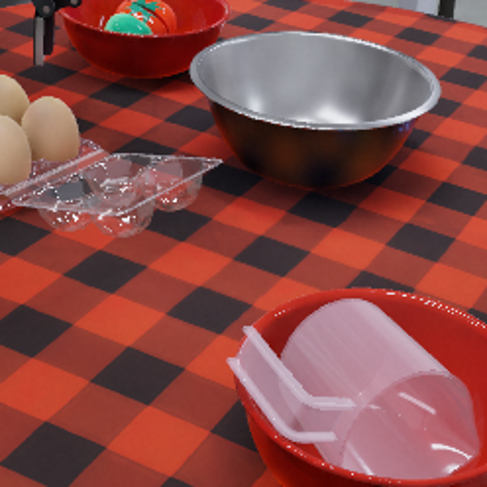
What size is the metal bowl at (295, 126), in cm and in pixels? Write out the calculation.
Real size ≈ 16.6 cm
Edges: (210, 109), (428, 109)
Size in pixels = 428 − 210 = 218 px
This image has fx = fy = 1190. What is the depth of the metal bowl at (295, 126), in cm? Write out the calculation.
Depth = focal length × real size / size in pixels = 1190 × 16.6 / 218 = 90.6 cm
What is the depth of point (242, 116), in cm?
88.1
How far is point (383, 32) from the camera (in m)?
1.269
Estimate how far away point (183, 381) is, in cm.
69.4
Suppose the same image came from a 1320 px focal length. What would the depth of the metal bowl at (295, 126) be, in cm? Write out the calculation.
Depth = focal length × real size / size in pixels = 1320 × 16.6 / 218 = 100.5 cm
